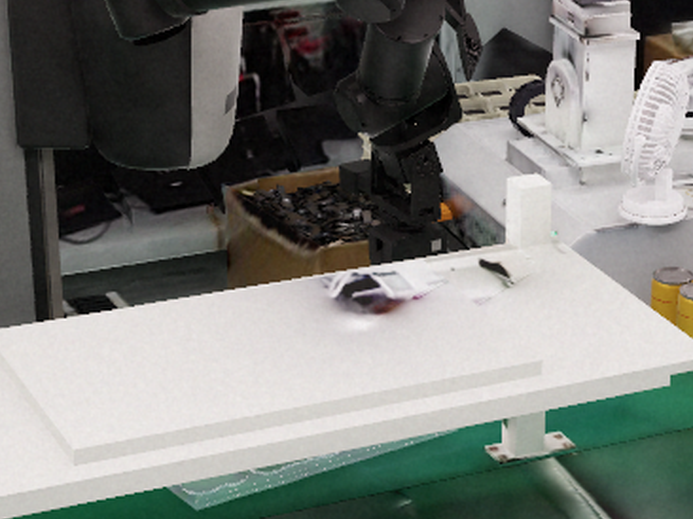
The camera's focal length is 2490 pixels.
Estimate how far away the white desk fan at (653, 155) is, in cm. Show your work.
True size ≈ 21.2 cm
Edge pixels: (652, 225), (655, 60)
Size in the image = √((655 - 652)² + (225 - 60)²) = 165 px
Depth = focal length · true size / size in the image = 2490 · 21.2 / 165 = 319.9 cm
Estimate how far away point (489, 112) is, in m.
3.771
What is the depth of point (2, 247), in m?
3.089
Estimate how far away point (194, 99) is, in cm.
296.5
